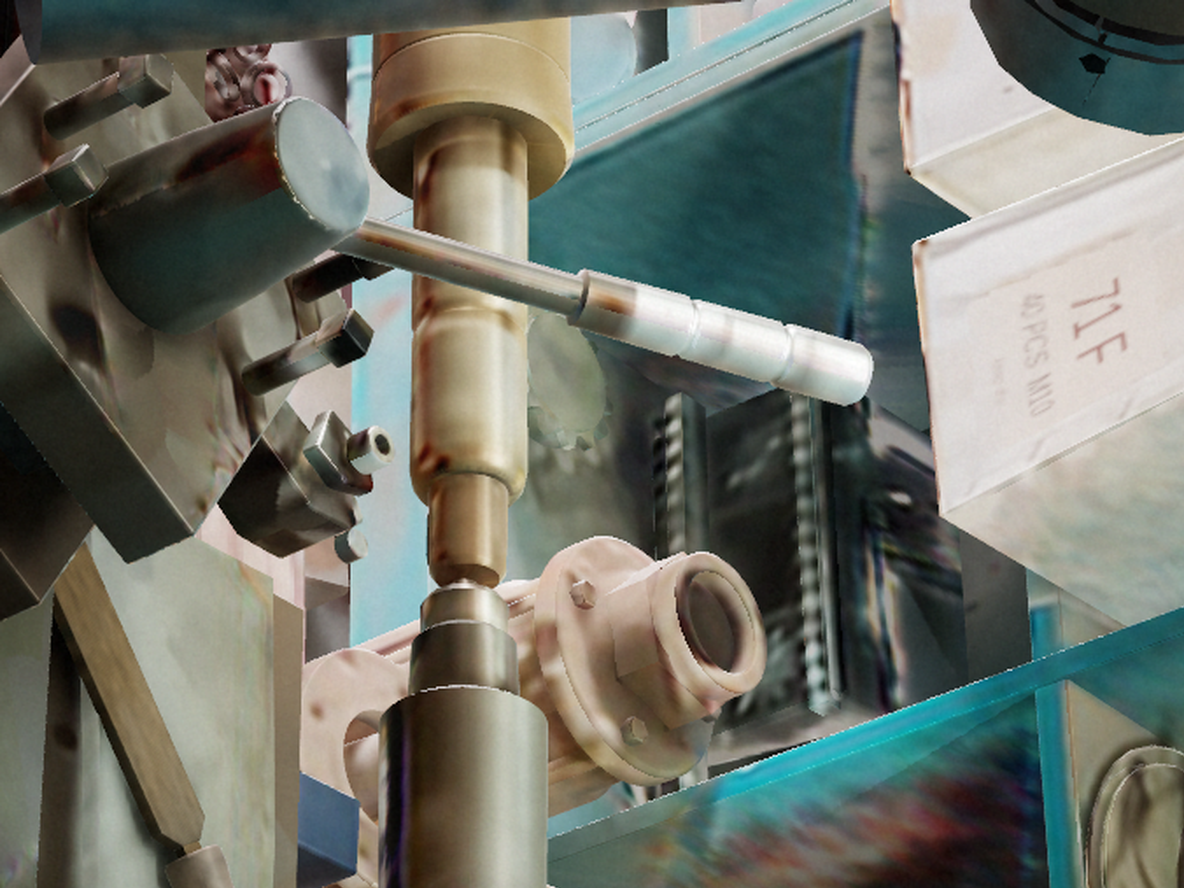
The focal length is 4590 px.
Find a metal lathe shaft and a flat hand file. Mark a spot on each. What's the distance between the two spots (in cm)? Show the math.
Metal lathe shaft: pixel (463, 365), depth ≈ 143.9 cm
Flat hand file: pixel (116, 706), depth ≈ 149.5 cm
Offset across the image ≈ 15.9 cm
Depth offset = 149.5 − 143.9 = 5.6 cm
Straight-line distance = √(offset across the image² + depth offset²) = √(15.9² + 5.6²) = 16.9 cm
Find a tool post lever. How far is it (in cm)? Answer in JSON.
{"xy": [190, 263], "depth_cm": 124.3}
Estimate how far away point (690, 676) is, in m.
2.377
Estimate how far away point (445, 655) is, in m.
1.393
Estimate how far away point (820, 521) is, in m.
2.790
